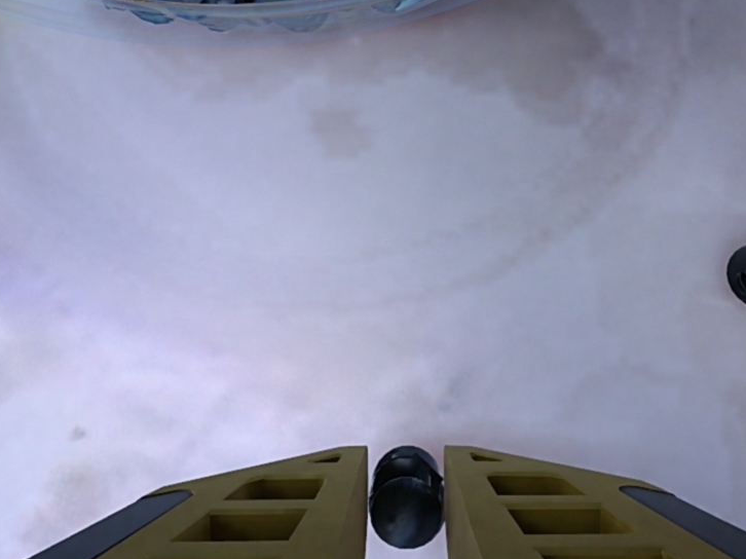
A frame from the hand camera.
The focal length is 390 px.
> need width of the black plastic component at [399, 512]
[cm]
1.3 centimeters
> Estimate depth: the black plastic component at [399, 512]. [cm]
7.0 centimeters
